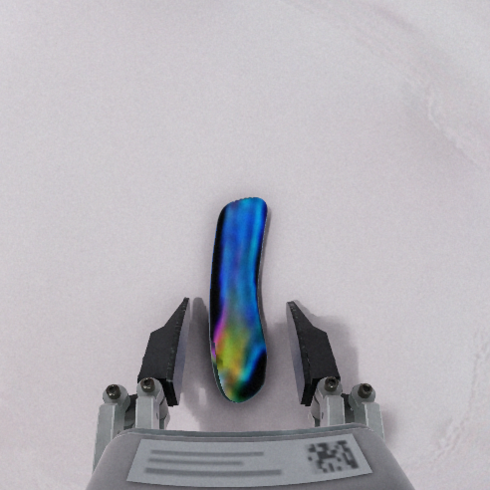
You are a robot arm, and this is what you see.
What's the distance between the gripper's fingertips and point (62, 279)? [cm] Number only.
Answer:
10.7
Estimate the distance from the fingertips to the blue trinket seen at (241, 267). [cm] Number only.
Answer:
1.9
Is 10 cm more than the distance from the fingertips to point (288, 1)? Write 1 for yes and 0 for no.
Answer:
0
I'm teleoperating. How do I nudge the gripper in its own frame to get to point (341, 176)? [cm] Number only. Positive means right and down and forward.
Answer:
6.6, -5.5, 5.6
